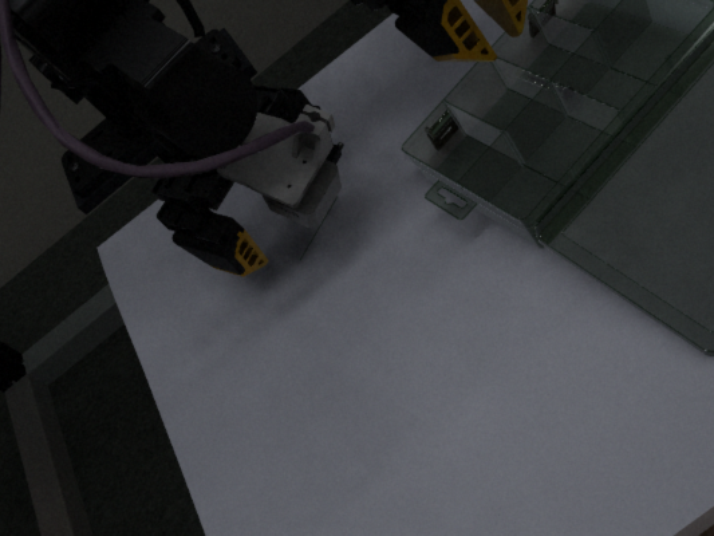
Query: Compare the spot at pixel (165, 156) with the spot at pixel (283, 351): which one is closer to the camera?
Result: the spot at pixel (283, 351)
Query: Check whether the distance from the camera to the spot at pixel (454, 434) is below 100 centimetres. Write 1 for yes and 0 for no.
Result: 1
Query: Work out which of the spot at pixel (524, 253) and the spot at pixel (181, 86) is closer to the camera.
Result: the spot at pixel (181, 86)
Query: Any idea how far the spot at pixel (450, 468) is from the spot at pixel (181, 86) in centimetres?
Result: 27 centimetres
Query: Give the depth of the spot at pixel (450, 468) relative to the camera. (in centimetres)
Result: 56 centimetres
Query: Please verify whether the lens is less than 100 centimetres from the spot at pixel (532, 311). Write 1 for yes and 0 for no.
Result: 1
